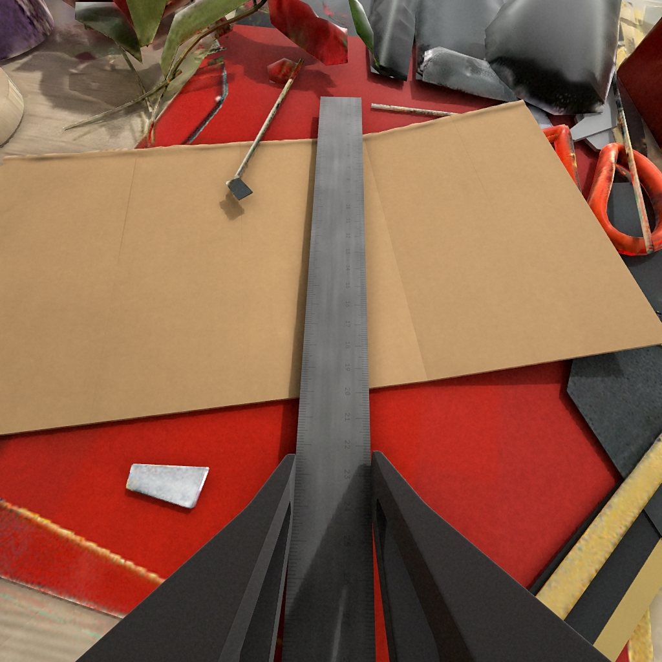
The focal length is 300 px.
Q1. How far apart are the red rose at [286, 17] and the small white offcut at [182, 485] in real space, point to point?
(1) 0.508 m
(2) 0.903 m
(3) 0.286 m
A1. 3

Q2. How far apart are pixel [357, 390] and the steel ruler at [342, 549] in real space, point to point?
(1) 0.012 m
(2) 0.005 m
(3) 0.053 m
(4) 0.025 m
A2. 3

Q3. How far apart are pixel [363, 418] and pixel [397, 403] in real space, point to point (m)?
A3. 0.024 m

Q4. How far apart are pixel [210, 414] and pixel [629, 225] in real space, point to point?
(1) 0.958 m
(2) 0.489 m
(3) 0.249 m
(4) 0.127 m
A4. 3

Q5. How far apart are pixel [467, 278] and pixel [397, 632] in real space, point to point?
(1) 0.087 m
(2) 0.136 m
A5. 2

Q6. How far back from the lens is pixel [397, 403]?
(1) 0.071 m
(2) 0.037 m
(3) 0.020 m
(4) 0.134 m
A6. 4

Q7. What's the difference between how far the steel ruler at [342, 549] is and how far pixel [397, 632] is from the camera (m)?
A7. 0.025 m

